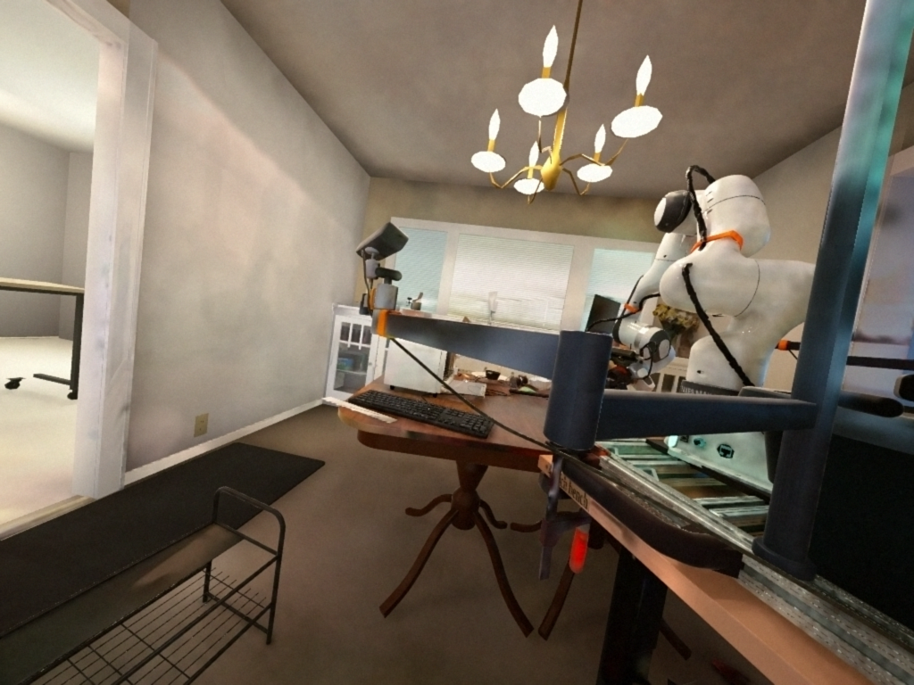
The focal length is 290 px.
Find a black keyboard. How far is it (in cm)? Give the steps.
Pixel: (400, 408)
Edge pixels: (355, 395), (491, 429)
Apparent size = sqrt((491 - 355)**2 + (429 - 395)**2) = 140 px
True size ~ 45.0 cm
Distance = focal length * true size / apparent size = 290 * 45.0 / 140 = 93.2 cm
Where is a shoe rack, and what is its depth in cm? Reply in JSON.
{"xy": [60, 625], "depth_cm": 63.4}
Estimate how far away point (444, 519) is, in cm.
121.0
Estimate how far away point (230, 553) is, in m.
1.189
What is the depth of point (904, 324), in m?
1.464
